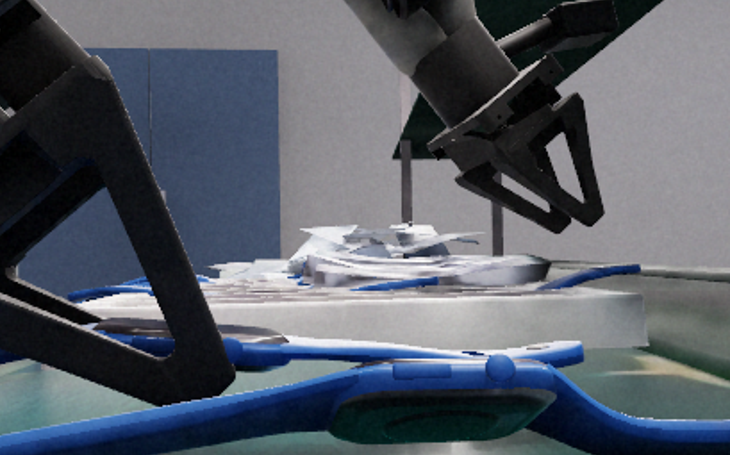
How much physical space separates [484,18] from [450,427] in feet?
4.72

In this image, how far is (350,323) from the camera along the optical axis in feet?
1.52

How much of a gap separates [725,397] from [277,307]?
230mm

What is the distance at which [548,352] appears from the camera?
25.2 cm

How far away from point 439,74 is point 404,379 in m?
0.39

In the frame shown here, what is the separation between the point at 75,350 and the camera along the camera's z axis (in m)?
0.21

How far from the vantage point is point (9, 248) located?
0.26 m

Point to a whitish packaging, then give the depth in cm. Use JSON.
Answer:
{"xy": [527, 264], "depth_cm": 65.0}

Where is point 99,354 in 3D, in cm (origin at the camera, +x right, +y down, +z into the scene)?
(-5.8, 2.8, 21.1)

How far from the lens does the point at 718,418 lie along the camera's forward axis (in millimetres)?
271

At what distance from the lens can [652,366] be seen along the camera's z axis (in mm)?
394

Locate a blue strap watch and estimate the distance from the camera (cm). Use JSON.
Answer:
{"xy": [506, 400], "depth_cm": 18.7}

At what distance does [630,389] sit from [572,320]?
0.14 m

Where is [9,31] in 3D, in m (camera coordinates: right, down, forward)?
(-0.077, -0.043, 0.212)

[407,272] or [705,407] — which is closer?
[705,407]

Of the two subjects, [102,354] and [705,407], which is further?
[705,407]

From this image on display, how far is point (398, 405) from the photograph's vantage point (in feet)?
0.61

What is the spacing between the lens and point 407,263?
2.536 feet
